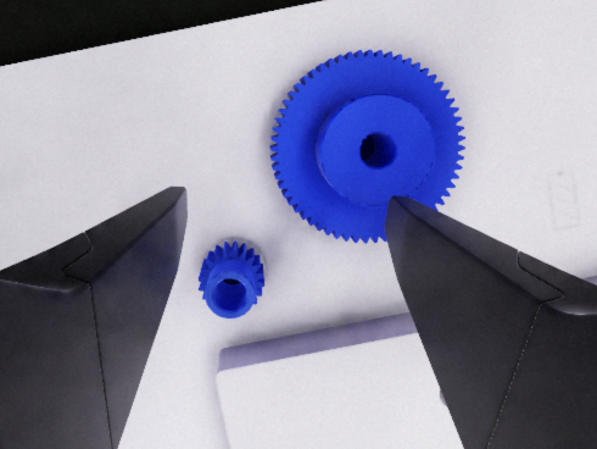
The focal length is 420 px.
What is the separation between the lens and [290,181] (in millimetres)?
134

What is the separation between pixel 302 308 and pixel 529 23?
12.4 centimetres

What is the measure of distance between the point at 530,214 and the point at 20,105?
0.589ft

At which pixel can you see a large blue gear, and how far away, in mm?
(322, 164), 124 mm

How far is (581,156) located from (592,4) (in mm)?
51

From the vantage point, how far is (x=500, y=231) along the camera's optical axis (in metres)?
0.158

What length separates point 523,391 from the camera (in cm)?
7.0

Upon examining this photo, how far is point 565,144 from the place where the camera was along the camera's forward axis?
0.152 meters

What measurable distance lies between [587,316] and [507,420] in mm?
25

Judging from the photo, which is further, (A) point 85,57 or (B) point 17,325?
(A) point 85,57

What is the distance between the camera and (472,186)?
15.2 centimetres

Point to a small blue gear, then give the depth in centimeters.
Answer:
[243,262], 13.9 centimeters

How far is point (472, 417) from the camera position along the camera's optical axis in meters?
0.083

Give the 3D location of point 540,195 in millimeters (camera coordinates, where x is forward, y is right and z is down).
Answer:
(156, 81, -13)

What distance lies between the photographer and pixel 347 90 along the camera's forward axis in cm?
12.9

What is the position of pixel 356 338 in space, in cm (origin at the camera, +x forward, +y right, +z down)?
(15.0, 1.7, 3.4)

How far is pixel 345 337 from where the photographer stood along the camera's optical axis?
0.499ft
